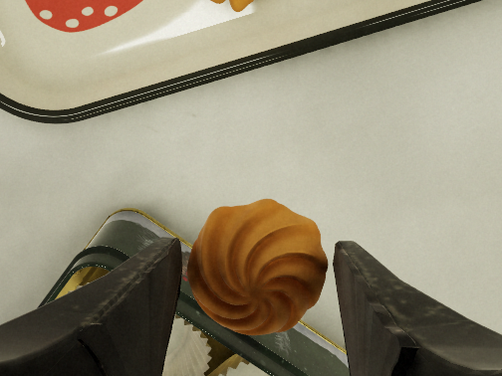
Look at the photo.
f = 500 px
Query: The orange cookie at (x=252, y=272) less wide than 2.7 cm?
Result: nope
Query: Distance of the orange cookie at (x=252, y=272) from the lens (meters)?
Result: 0.136 m
